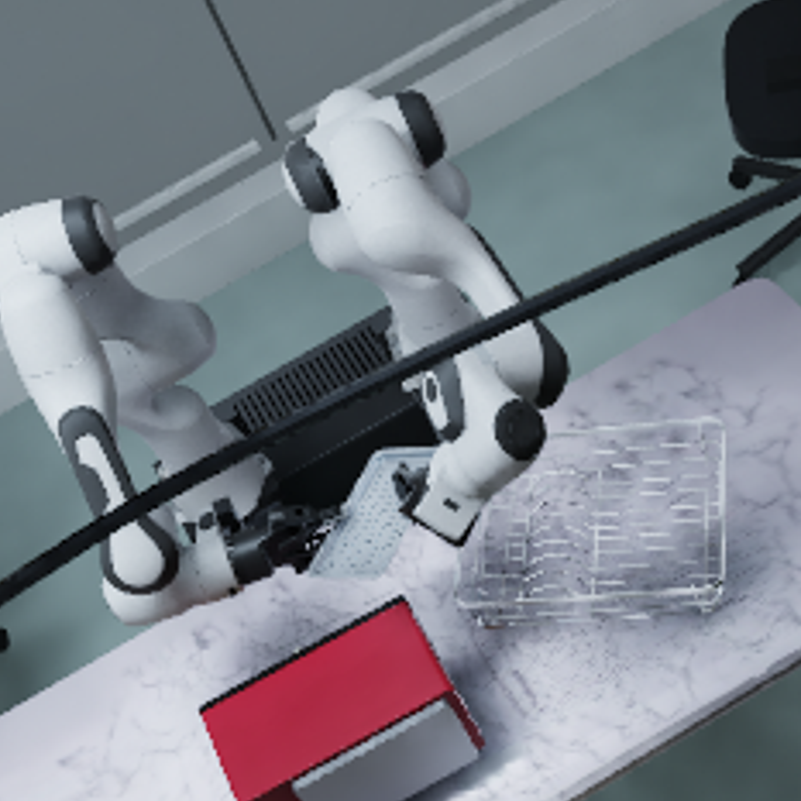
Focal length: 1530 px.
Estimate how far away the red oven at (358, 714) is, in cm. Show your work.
True size ≈ 32.0 cm
Edge pixels: (230, 783), (444, 670)
Size in the image = √((444 − 230)² + (783 − 670)²) = 242 px
Depth = focal length × true size / size in the image = 1530 × 32.0 / 242 = 202.3 cm
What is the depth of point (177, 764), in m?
2.31
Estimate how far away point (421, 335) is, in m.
2.48
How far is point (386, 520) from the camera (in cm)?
209.0
